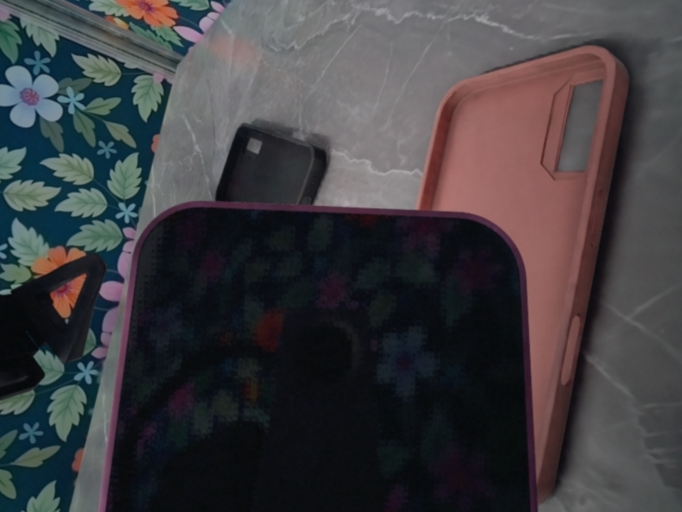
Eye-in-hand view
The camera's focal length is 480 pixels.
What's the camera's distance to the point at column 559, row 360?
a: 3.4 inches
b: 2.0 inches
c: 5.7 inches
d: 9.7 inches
c

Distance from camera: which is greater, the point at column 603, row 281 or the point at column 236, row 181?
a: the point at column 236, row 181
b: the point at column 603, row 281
a

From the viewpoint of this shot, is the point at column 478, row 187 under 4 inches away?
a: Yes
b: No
b

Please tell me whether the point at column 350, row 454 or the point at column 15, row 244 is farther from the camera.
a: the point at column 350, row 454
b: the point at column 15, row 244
b

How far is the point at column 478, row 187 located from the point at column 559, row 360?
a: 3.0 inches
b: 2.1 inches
a

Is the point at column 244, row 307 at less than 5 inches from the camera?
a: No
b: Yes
b

